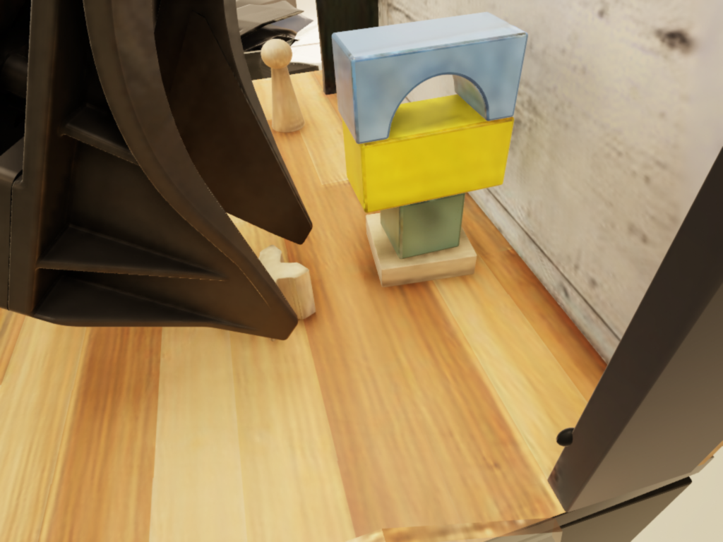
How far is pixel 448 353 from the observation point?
182mm

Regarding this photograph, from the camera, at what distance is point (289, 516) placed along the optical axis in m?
0.141

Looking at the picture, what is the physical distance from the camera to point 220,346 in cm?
19.1

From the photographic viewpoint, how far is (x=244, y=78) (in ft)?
0.547

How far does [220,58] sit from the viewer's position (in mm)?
157

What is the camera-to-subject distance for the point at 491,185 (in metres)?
0.188

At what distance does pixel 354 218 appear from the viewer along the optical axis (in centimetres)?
25.1

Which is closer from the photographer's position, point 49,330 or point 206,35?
point 206,35

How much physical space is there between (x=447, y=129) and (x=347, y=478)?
0.125m

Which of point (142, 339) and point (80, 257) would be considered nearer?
point (80, 257)

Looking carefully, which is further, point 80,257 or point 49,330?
point 49,330

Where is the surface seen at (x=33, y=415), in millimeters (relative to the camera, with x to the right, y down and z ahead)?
(-122, 54, 171)

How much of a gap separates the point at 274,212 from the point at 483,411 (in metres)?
0.115

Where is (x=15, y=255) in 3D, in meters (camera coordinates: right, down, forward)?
(-0.084, -0.004, 0.112)

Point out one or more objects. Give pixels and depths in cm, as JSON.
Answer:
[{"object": "blue arch block", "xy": [460, 51], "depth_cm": 14.8}, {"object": "wooden square", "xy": [417, 267], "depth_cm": 20.5}, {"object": "yellow block", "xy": [421, 164], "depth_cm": 17.2}]

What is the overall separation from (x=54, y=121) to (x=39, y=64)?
1.4cm

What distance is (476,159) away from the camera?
17.8 cm

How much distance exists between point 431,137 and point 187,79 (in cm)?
8.9
